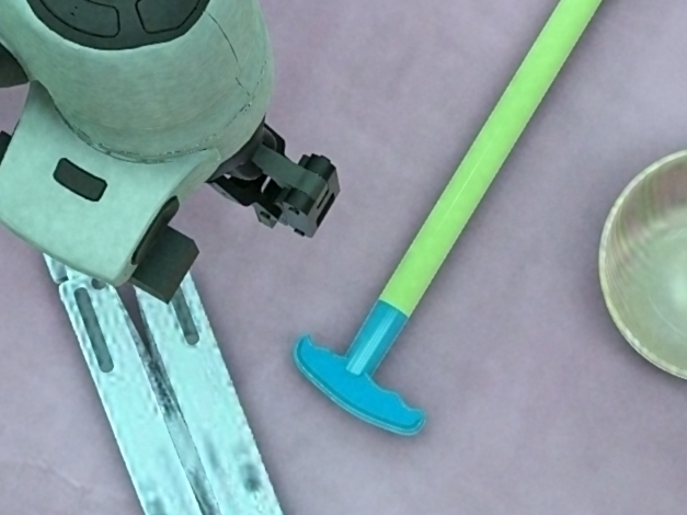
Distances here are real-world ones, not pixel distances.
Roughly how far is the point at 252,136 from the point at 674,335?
1.313 ft

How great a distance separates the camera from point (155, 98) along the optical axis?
3.821 ft

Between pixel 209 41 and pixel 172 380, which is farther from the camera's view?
pixel 172 380

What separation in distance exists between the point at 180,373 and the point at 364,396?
0.095m

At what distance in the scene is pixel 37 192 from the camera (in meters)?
1.266

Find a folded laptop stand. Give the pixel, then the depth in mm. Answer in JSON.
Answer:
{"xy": [173, 415], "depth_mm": 1651}

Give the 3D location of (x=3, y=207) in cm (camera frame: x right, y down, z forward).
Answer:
(-13.3, -2.0, 126.9)

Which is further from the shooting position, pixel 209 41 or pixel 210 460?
pixel 210 460

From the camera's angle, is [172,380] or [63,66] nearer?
[63,66]

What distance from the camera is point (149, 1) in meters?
1.127

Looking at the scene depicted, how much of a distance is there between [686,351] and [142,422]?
11.00 inches

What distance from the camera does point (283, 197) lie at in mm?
1365

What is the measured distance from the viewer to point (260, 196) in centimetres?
139.7

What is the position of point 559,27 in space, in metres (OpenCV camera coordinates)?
(0.112, -0.119, 1.673)

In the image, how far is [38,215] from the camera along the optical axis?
1.266 metres

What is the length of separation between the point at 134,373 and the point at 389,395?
0.131m

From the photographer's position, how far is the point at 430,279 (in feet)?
5.438

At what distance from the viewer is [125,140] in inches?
48.64
